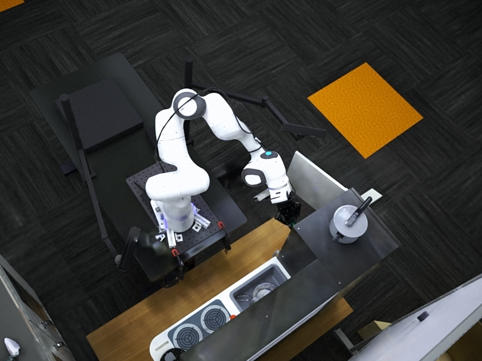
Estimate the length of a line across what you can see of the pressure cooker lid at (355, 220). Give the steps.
True size ~ 11.8 cm
Opposite edges: (350, 205), (361, 234)
Size in the image = sqrt((361 - 350)**2 + (234 - 205)**2) = 31 px
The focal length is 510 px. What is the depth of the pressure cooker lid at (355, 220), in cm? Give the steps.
Distance = focal length * true size / size in the image = 510 * 11.8 / 31 = 194.1 cm
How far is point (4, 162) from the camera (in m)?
3.170
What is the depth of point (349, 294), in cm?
303.9
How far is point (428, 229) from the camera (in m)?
3.301
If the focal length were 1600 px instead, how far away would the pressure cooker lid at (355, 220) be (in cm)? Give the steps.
Distance = focal length * true size / size in the image = 1600 * 11.8 / 31 = 609.0 cm
